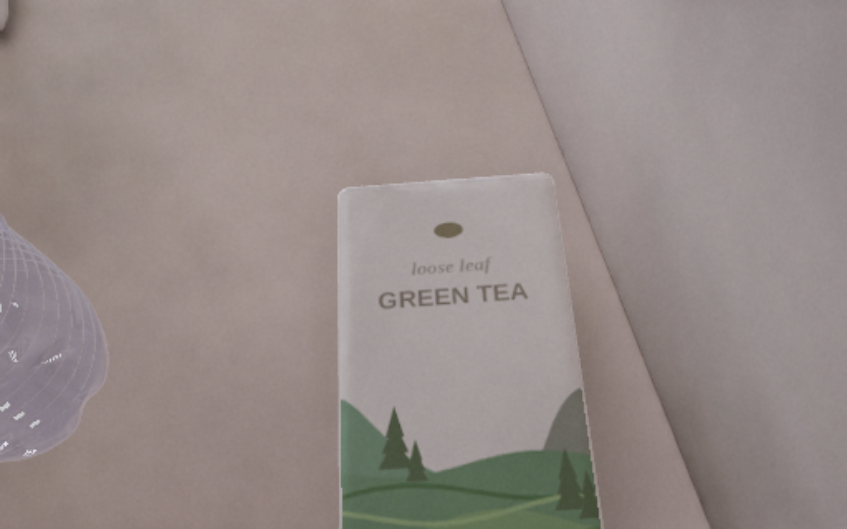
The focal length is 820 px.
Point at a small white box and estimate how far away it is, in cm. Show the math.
Position in the image: (422, 362)
Edges: (339, 353), (578, 351)
Apparent span = √((578 − 339)² + (353 − 351)²) = 239 px
Physical span ≈ 5.6 cm
Distance = focal length × physical span ÷ apparent span = 820 × 5.6 ÷ 239 = 19.2 cm
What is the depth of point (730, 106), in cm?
16.6
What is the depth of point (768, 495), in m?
0.195
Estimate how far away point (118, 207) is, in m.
0.303
